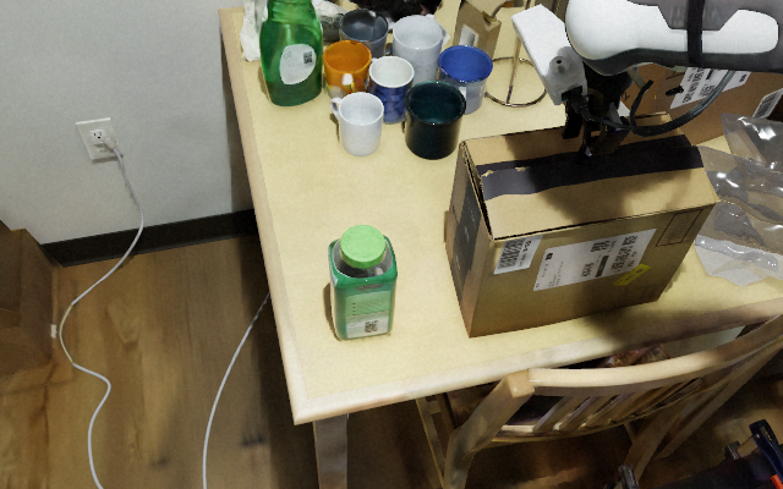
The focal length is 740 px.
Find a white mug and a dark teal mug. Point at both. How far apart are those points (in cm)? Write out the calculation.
White mug: pixel (362, 125), depth ~ 122.1 cm
Dark teal mug: pixel (438, 103), depth ~ 130.3 cm
Difference in the image plane ~ 14.0 cm
Depth difference = 130.3 - 122.1 = 8.2 cm
Straight-line distance = sqrt(difference in the image plane**2 + depth difference**2) = sqrt(14.0**2 + 8.2**2) = 16.2 cm
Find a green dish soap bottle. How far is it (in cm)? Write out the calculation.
Location: (294, 72)
Edges: (259, 53), (322, 53)
Size in the image = 322 - 259 = 63 px
Real size ~ 10.9 cm
Distance from the camera = focal length * real size / size in the image = 740 * 10.9 / 63 = 128.0 cm
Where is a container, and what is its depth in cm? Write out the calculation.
Location: (368, 311)
Edges: (330, 290), (396, 285)
Size in the image = sqrt((396 - 330)**2 + (290 - 285)**2) = 66 px
Real size ~ 8.9 cm
Distance from the camera = focal length * real size / size in the image = 740 * 8.9 / 66 = 99.8 cm
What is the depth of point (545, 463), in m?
1.787
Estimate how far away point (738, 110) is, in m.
1.299
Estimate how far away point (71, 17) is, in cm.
146.1
